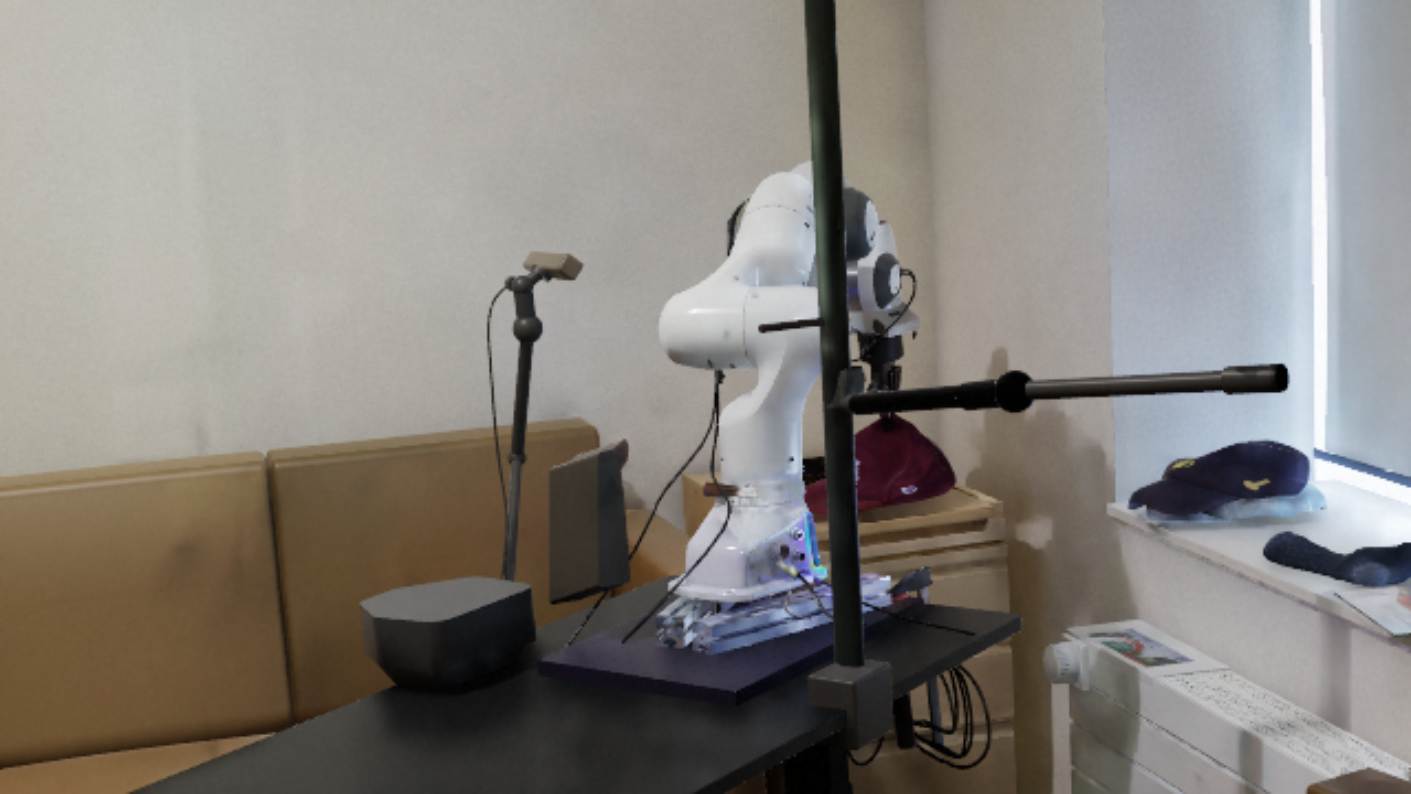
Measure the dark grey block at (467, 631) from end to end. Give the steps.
Physical size ≈ 22.2 cm
Edges: (364, 647), (533, 621)
Size in pixels = √((533 − 364)² + (647 − 621)²) = 171 px
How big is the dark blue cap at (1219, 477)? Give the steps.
Physical size ≈ 26.2 cm
Edges: (1133, 493), (1309, 461)
Size in pixels = √((1309 − 1133)² + (493 − 461)²) = 179 px
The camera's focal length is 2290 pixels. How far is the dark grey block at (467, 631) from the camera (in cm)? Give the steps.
Depth = focal length × physical size / size in pixels = 2290 × 22.2 / 171 = 297.3 cm
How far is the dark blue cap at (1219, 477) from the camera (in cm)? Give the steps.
Depth = focal length × physical size / size in pixels = 2290 × 26.2 / 179 = 335.2 cm
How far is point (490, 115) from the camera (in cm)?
405.7
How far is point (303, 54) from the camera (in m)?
3.959
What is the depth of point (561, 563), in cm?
302.9
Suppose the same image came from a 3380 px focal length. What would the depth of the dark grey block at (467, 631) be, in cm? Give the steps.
Depth = focal length × physical size / size in pixels = 3380 × 22.2 / 171 = 438.8 cm
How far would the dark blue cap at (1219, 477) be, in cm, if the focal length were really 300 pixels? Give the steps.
Depth = focal length × physical size / size in pixels = 300 × 26.2 / 179 = 43.9 cm
